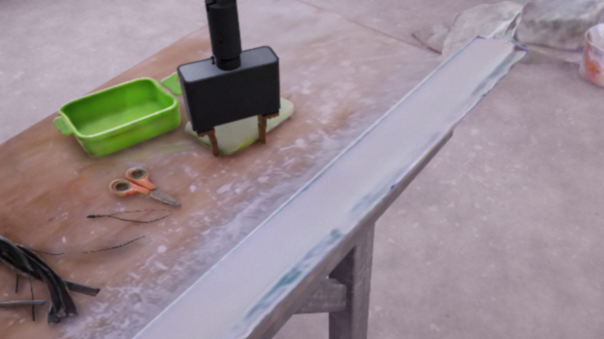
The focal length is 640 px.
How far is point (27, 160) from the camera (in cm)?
101.2
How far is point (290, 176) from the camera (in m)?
1.008
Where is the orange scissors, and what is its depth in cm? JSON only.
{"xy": [141, 188], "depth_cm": 96.4}
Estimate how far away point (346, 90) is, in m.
1.171
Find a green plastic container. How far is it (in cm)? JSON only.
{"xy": [138, 116], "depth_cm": 109.3}
